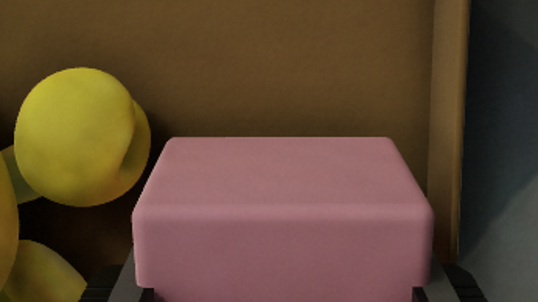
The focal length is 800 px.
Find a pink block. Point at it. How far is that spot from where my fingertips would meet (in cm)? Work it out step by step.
Where the fingertips would meet: pixel (282, 296), depth ≈ 15.5 cm
Pink block: pixel (223, 246), depth ≈ 12.9 cm
Ahead = object depth - fingertip depth = 12.9 - 15.5 = -2.6 cm
Right of the fingertips ≈ -0.9 cm
Down from the fingertips ≈ -0.9 cm
Distance = √(ahead² + right² + down²) = √((-2.6)² + (-0.9)² + (-0.9)²) = 2.9 cm
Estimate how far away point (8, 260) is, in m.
0.16
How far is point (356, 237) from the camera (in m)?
0.13
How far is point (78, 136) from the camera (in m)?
0.15
